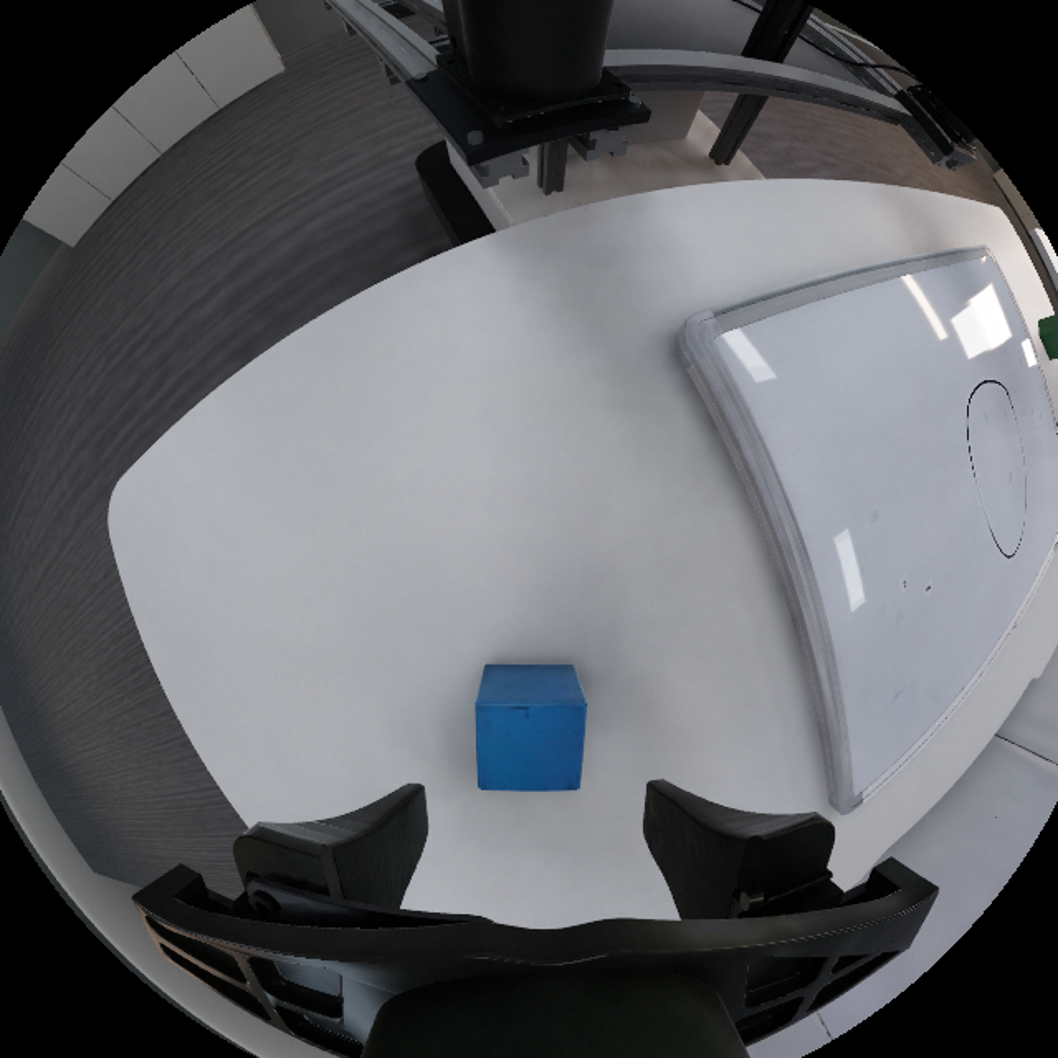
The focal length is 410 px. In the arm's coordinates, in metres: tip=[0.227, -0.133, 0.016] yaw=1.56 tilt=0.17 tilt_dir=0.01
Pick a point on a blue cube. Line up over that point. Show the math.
Blue cube: pixel (514, 701)
Where the gripper would land: (534, 745)
Gap right in the picture ≈ -0.009 m
Gap up in the picture ≈ 0.021 m
Picture right, in the arm's axes = (cos(yaw), sin(yaw)) = (cos(1.56), sin(1.56)) = (0.011, 1.000)
Picture up, in the arm's axes = (-sin(yaw), cos(yaw)) = (-1.000, 0.011)
Move = gap right × picture right + gap up × picture up = -0.009 × (0.011, 1.000) + 0.021 × (-1.000, 0.011) = (-0.021, -0.009) m
Goal = tip + move = (0.227, -0.133) + (-0.021, -0.009) = (0.206, -0.142) m
Length of the move = √((-0.021)² + (-0.009)²) = 0.023 m
Already lined up (within 0.02 m)? 0.023 ≥ 0.02, so no
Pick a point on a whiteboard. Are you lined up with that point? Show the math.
Whiteboard: pixel (915, 579)
Where the gripper would land: (534, 745)
Gap right in the picture ≈ 0.270 m
Gap up in the picture ≈ 0.061 m
Picture right, in the arm's axes = (cos(yaw), sin(yaw)) = (cos(1.56), sin(1.56)) = (0.011, 1.000)
Picture up, in the arm's axes = (-sin(yaw), cos(yaw)) = (-1.000, 0.011)
Move = gap right × picture right + gap up × picture up = 0.270 × (0.011, 1.000) + 0.061 × (-1.000, 0.011) = (-0.058, 0.271) m
Goal = tip + move = (0.227, -0.133) + (-0.058, 0.271) = (0.169, 0.138) m
Length of the move = √((-0.058)² + 0.271²) = 0.277 m
Lined up (within 0.02 m)? 0.277 ≥ 0.02, so no
